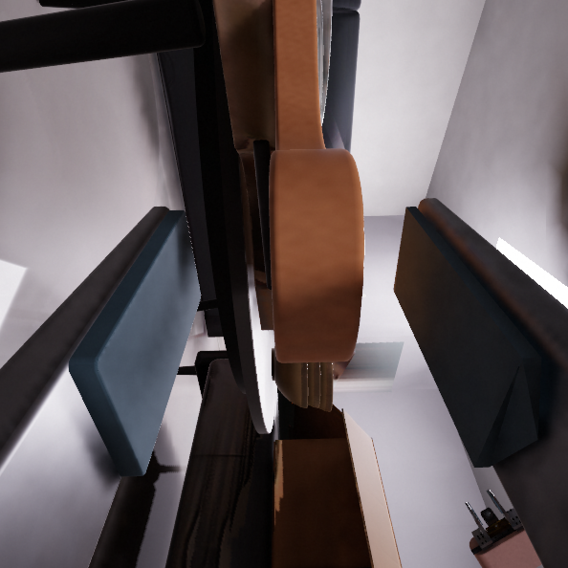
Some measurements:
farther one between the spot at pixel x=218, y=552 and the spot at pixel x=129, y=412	spot at pixel x=218, y=552
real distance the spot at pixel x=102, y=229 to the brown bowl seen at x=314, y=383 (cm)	71.8
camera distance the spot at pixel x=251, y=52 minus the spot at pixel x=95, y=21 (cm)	-6.8
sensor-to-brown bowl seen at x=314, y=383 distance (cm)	51.8
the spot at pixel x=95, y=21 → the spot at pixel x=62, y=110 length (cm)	71.3
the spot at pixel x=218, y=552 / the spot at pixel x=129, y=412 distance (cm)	90.2
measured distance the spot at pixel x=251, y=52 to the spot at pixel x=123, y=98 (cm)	114.7
